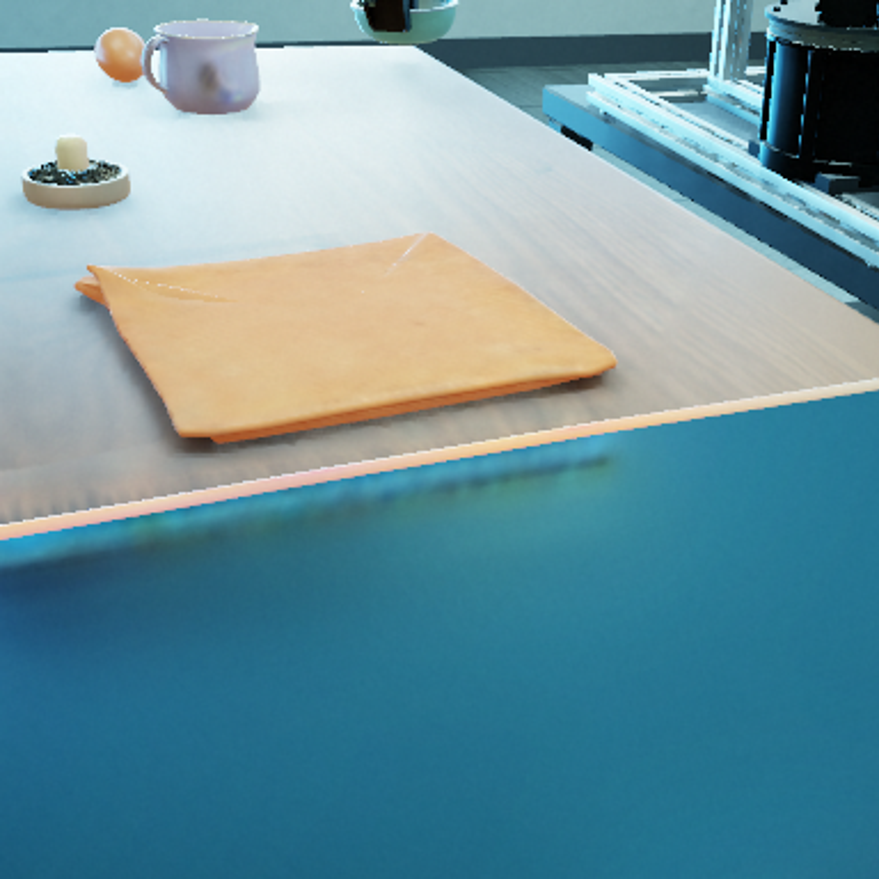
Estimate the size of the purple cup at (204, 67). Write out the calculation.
Actual span: about 6.4 cm
Edges: (141, 67), (258, 67)
Span in the image = 258 - 141 = 117 px
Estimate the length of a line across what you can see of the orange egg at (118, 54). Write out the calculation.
Actual span: about 3.2 cm
Edges: (117, 79), (121, 27)
Span in the image = sqrt((121 - 117)^2 + (79 - 27)^2) = 52 px
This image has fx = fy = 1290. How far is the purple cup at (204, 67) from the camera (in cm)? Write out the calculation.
Distance = focal length * actual span / span in the image = 1290 * 6.4 / 117 = 70.6 cm
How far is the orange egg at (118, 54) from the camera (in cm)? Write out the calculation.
Distance = focal length * actual span / span in the image = 1290 * 3.2 / 52 = 79.4 cm
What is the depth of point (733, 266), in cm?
55.2
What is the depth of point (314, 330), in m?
0.44
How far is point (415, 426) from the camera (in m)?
0.40
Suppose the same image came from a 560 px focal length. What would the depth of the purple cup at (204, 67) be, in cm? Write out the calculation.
Distance = focal length * actual span / span in the image = 560 * 6.4 / 117 = 30.6 cm
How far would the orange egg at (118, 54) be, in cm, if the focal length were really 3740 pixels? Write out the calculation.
Distance = focal length * actual span / span in the image = 3740 * 3.2 / 52 = 230.2 cm
